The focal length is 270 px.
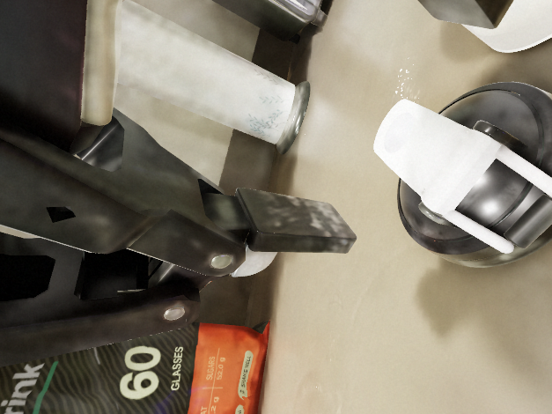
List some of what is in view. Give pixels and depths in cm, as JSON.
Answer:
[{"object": "bottle lid", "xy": [518, 165], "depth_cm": 8.2}, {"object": "white cylinder", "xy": [228, 93], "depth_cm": 50.1}]

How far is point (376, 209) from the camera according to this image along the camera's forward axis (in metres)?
0.21

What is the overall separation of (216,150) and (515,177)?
62.1 centimetres

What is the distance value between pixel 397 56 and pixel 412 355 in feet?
0.87

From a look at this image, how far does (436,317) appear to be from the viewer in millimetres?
132

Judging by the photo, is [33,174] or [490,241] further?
[490,241]

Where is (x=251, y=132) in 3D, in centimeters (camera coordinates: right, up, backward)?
(-3.1, 14.6, -55.9)

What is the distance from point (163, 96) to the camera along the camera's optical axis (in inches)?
20.54

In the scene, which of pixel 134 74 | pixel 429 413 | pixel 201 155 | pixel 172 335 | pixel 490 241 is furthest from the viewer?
pixel 201 155

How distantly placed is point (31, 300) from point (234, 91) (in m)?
0.49

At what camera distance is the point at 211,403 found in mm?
318

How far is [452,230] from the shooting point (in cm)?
11.0

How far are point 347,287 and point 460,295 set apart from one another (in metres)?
0.11

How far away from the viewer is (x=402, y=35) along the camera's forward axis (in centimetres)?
24.8

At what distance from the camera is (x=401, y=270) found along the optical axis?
16.8 cm

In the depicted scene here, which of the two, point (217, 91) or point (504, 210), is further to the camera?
point (217, 91)

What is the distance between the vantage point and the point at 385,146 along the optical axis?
145mm

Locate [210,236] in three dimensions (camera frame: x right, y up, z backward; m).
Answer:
(-0.012, -0.007, -0.061)
